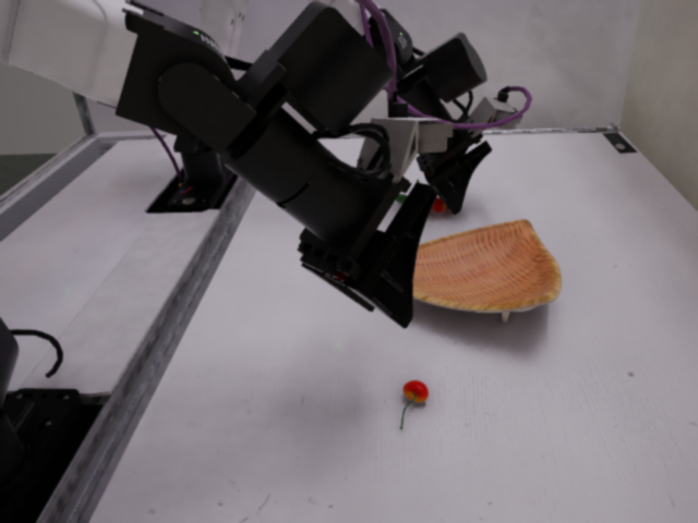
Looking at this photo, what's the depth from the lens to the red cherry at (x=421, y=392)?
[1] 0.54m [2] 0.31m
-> 1
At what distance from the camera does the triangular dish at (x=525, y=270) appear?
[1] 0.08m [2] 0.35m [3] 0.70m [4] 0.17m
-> 3
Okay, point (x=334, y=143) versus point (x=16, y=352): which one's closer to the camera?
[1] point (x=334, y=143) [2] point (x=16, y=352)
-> 2
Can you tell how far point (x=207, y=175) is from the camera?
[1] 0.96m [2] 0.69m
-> 1
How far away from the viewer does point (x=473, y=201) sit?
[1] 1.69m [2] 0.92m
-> 2
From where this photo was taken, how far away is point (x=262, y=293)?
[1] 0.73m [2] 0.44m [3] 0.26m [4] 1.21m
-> 1
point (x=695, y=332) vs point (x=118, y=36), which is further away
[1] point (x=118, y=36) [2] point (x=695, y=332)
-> 2
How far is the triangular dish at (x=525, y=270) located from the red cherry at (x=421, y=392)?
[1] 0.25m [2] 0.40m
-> 1
